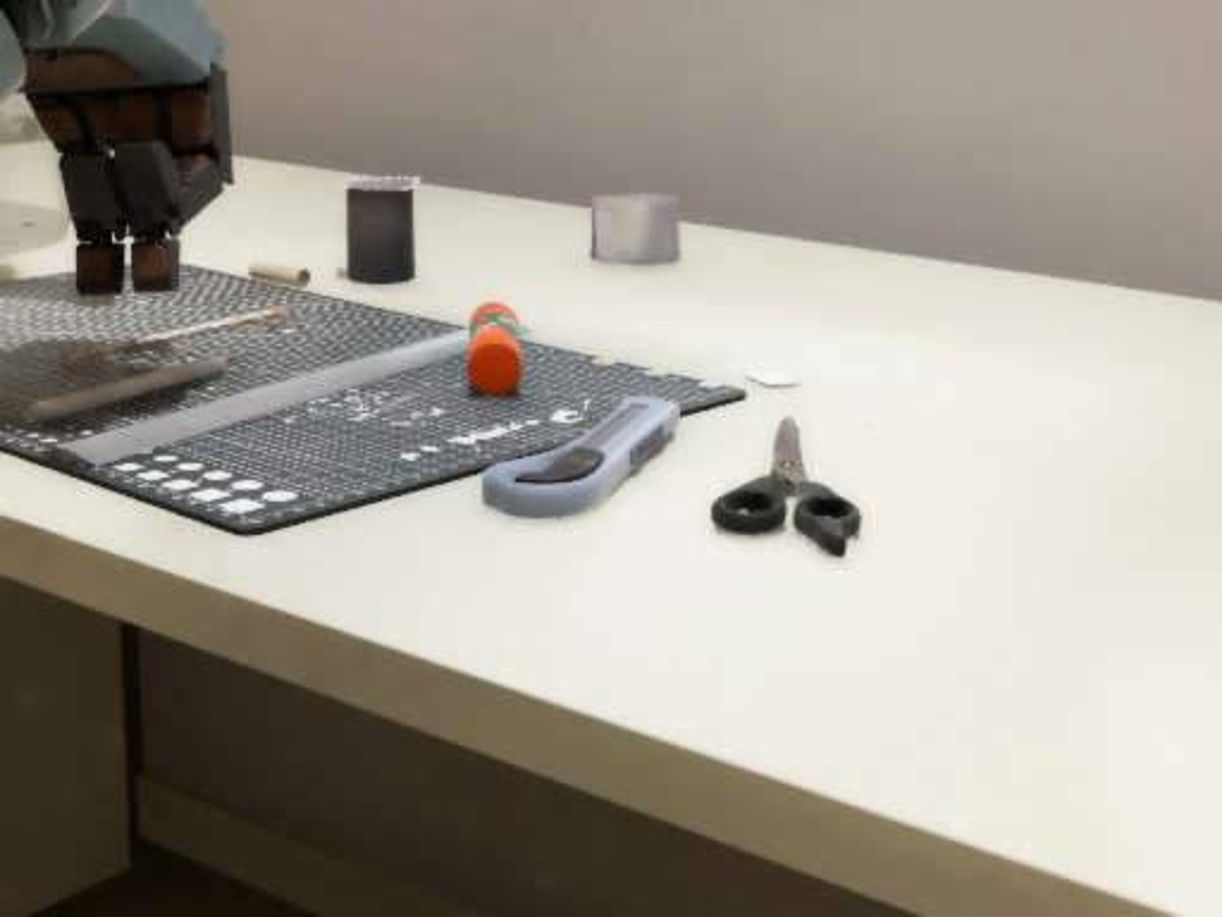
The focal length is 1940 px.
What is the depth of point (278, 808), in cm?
189.4
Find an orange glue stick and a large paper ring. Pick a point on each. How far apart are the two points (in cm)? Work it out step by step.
Orange glue stick: pixel (500, 321), depth ≈ 92.4 cm
Large paper ring: pixel (655, 228), depth ≈ 122.8 cm
Offset across the image ≈ 11.4 cm
Depth offset = 122.8 − 92.4 = 30.4 cm
Total distance = √(offset across the image² + depth offset²) = √(11.4² + 30.4²) = 32.5 cm
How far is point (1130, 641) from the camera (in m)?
0.62
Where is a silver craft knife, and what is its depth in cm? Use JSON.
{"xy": [206, 368], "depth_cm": 90.0}
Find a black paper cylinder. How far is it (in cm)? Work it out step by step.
Position in the image: (383, 249)
Edges: (346, 230), (414, 230)
Apparent size = 414 − 346 = 68 px
Actual size ≈ 4.0 cm
Depth = focal length × actual size ÷ apparent size = 1940 × 4.0 ÷ 68 = 114.1 cm
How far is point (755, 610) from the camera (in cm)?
63.8
